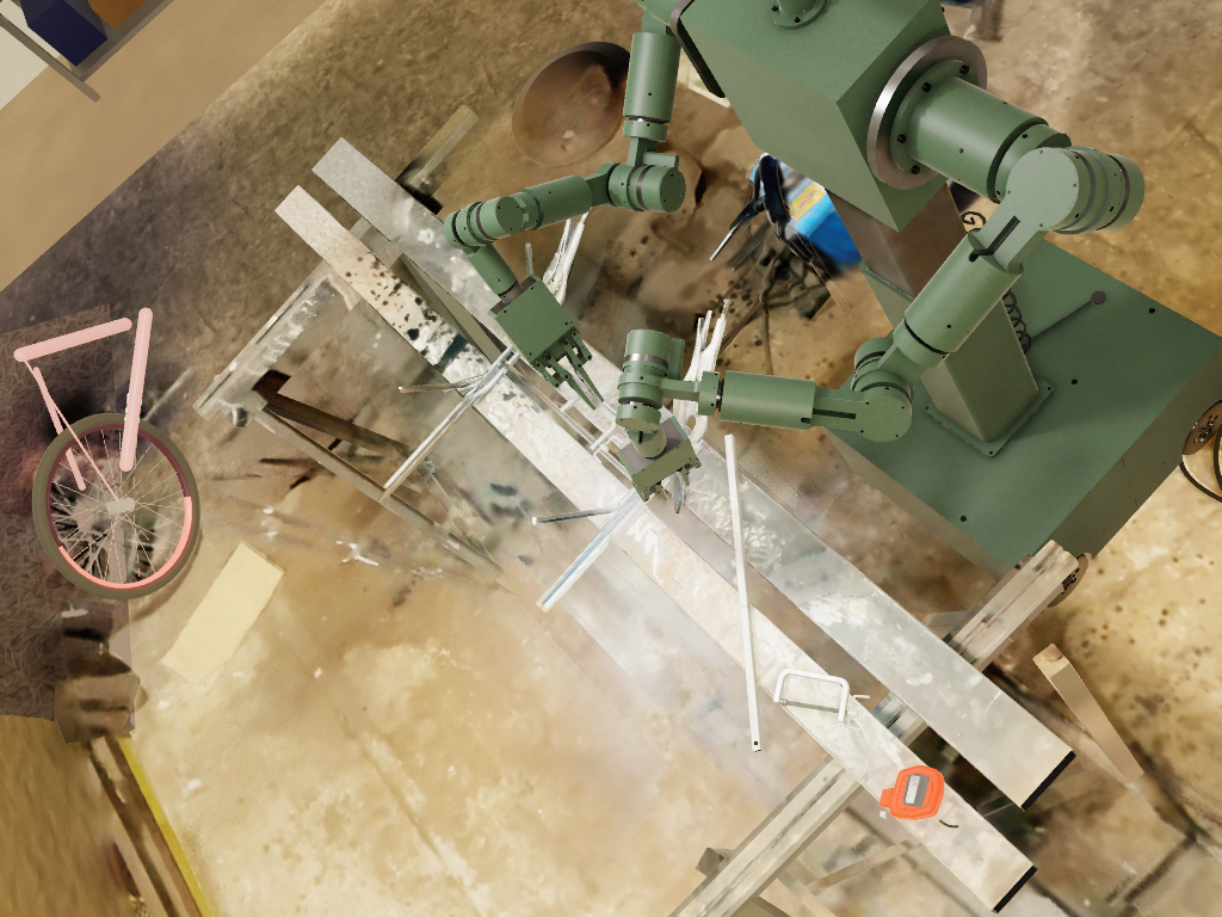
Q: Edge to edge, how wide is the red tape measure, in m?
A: About 0.08 meters
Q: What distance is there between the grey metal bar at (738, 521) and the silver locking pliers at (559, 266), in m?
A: About 0.62 meters
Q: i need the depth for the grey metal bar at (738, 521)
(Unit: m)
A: About 1.99 meters
